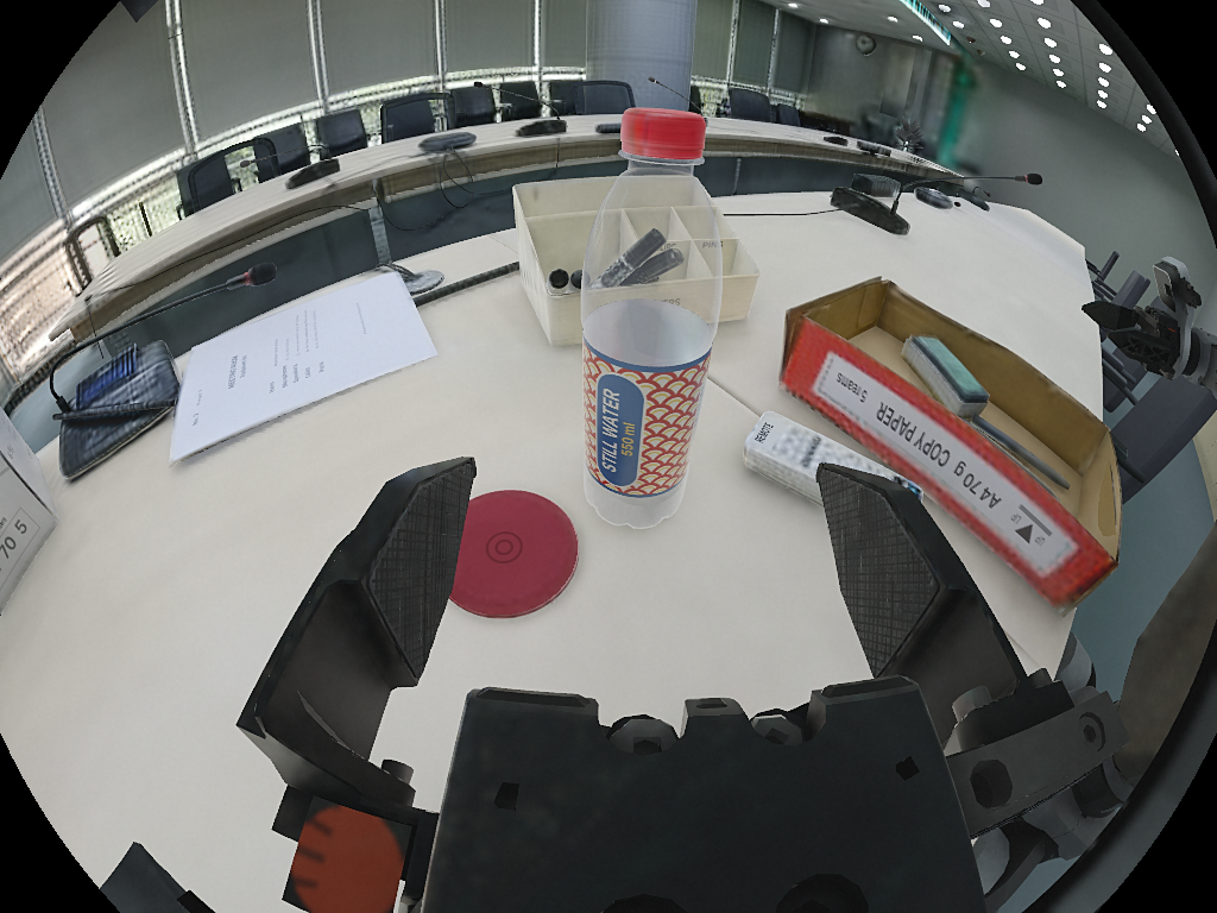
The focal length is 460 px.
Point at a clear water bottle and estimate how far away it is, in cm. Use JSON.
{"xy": [649, 250], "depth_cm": 15.9}
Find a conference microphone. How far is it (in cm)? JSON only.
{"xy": [162, 379], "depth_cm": 34.4}
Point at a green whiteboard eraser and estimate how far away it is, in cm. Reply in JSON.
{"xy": [945, 373], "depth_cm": 36.9}
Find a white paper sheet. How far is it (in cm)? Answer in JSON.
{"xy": [241, 378], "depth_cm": 36.1}
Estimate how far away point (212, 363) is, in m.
0.37
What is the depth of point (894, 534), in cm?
7.0
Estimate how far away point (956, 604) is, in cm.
5.5
